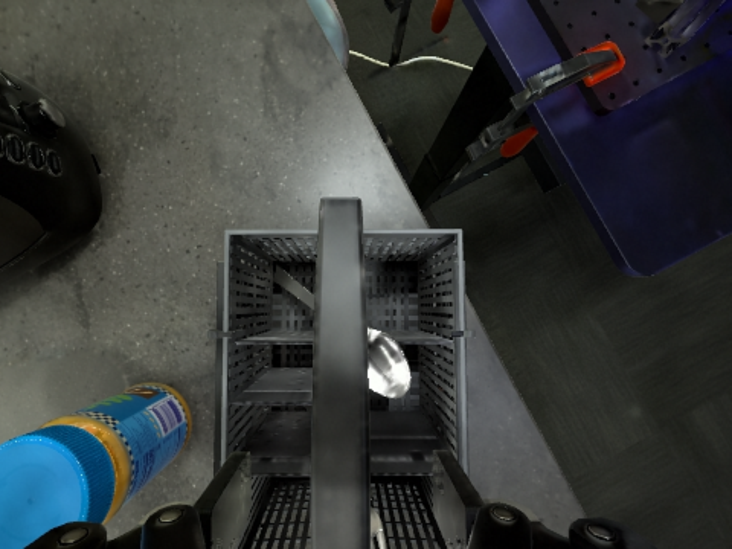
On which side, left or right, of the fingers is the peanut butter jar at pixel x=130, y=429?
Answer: That's left.
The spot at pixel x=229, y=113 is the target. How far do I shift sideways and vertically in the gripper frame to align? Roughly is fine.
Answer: Aligning the claw with the spot at pixel x=229, y=113 in the gripper frame takes 11 cm to the left and 24 cm up.
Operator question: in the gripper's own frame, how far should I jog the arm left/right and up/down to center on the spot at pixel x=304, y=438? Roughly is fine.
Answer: Aligning the claw with the spot at pixel x=304, y=438 in the end effector's frame takes 3 cm to the left and 4 cm down.
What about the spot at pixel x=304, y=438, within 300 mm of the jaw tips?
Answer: Yes
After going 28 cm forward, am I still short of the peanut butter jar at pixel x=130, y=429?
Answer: No
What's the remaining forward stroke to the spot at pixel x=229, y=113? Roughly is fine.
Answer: 20 cm along the approach axis.
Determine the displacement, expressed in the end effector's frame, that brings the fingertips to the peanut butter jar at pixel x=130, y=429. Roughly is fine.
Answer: Shift 15 cm to the left, 3 cm down and 12 cm forward.
